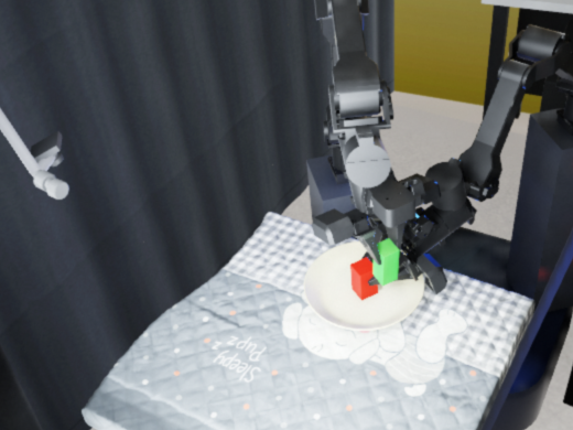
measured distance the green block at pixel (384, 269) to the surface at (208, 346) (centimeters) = 30.7
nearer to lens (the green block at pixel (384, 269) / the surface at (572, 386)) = green block at pixel (384, 269)
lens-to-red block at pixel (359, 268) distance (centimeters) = 113.8
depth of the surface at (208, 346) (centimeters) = 112.5
